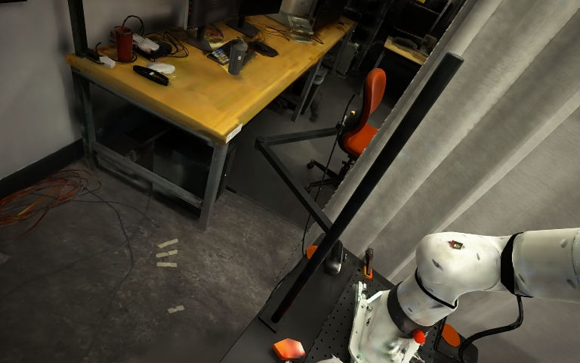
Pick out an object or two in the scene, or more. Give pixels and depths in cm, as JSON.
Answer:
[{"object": "red cup", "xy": [123, 39], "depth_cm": 147.3}, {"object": "round orange coaster", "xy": [450, 332], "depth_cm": 93.2}]

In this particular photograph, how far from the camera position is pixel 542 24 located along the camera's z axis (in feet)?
2.448

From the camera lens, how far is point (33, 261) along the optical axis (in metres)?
1.447

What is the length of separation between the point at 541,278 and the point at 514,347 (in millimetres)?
1374

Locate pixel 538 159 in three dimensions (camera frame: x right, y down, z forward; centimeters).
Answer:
(85.8, -7.4, 102.0)

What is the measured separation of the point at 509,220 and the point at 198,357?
1.462 meters

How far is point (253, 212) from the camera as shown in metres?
2.127

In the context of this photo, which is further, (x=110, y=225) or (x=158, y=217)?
(x=158, y=217)

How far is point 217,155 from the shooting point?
1.469 meters

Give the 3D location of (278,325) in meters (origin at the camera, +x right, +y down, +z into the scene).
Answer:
(-0.030, 0.371, 0.763)

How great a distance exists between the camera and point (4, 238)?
1476 millimetres

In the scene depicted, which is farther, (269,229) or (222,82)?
(269,229)

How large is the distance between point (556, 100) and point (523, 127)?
0.335ft

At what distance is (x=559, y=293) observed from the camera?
0.435 m

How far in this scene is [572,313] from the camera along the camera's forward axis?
1.215 metres

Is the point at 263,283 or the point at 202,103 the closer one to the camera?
the point at 202,103

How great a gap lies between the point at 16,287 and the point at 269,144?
4.887ft

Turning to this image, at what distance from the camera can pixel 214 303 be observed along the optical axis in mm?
1589
